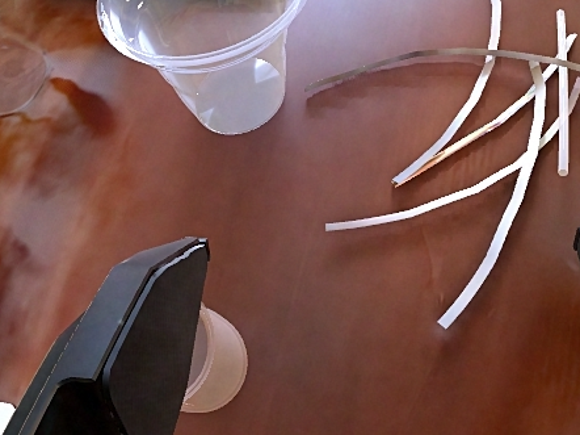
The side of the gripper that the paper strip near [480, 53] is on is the right.
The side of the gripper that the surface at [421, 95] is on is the right.
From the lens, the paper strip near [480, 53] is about 296 mm away.
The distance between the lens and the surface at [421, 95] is 288 mm.
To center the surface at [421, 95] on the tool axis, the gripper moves 29 mm right and 20 mm down.
